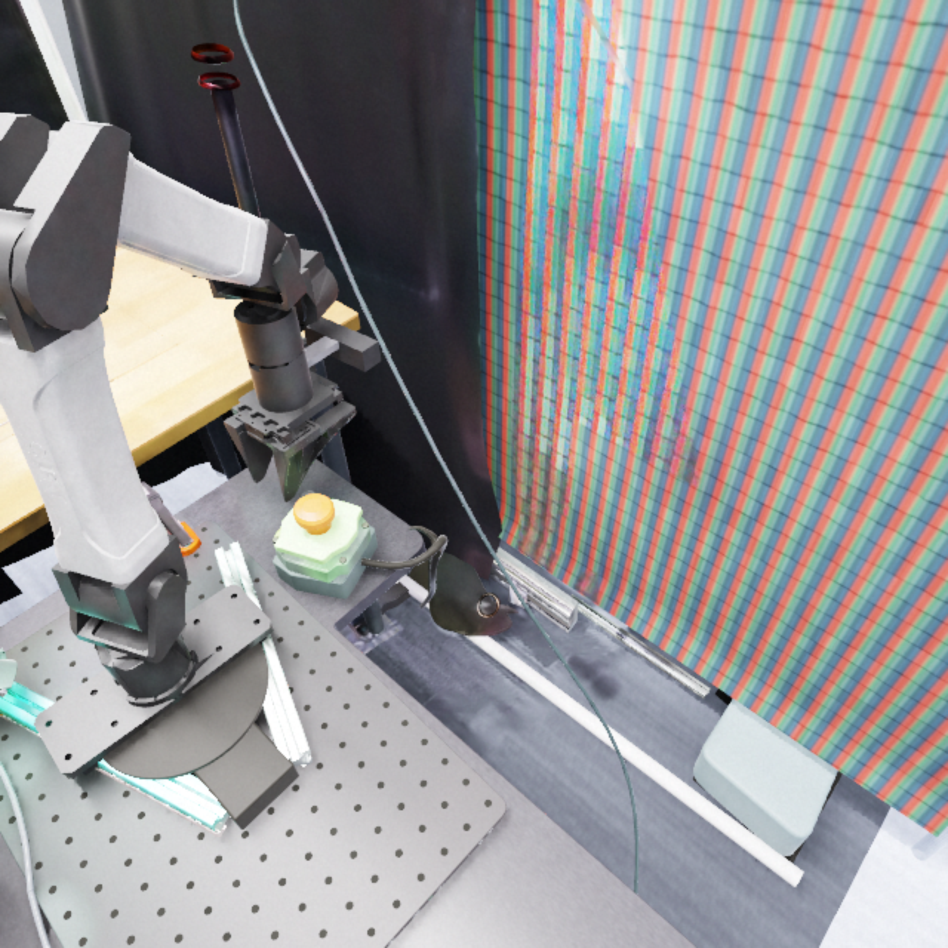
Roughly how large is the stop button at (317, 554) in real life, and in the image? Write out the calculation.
Actual size ≈ 10.5 cm
Edge pixels: (297, 590), (347, 502)
Size in the image = sqrt((347 - 297)^2 + (590 - 502)^2) = 101 px
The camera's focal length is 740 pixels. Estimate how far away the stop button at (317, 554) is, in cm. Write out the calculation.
Distance from the camera = focal length * actual size / size in the image = 740 * 10.5 / 101 = 76.9 cm
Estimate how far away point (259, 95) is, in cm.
111.6
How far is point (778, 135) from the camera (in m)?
0.812
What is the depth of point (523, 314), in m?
1.241
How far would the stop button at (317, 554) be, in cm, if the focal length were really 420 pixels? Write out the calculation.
Distance from the camera = focal length * actual size / size in the image = 420 * 10.5 / 101 = 43.7 cm
